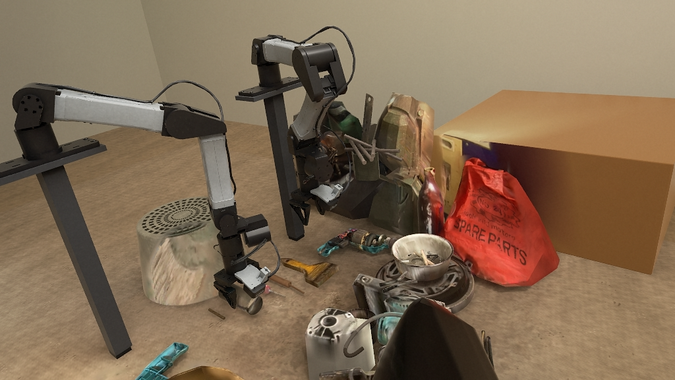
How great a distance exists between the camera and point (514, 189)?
126.9 centimetres

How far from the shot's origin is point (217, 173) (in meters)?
1.05

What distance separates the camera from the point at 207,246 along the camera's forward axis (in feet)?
4.10

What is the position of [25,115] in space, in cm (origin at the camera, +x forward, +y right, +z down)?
(84.5, -57.5, -13.7)

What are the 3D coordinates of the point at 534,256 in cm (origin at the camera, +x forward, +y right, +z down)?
(117.9, 50.8, 17.2)

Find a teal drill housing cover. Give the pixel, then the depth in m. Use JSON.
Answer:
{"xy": [155, 374], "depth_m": 1.004}

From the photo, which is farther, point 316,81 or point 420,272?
point 420,272

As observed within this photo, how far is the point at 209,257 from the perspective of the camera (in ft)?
4.13

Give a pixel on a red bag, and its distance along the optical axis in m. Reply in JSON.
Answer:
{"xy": [505, 220], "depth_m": 1.250}

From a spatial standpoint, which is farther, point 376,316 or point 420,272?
point 420,272

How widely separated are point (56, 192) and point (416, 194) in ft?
3.02

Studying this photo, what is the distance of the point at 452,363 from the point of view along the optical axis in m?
0.66

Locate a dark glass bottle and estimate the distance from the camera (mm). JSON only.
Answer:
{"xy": [430, 208], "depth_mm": 1301}

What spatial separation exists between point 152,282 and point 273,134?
542 mm

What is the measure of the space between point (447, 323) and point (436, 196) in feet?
2.07

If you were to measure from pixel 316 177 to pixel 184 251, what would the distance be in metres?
0.40

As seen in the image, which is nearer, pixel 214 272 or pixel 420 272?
pixel 420 272

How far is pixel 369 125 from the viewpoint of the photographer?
4.353ft

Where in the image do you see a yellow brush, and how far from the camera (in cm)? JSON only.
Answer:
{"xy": [315, 275], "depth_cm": 129.9}

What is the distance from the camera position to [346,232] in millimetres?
1453

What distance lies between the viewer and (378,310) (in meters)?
1.09
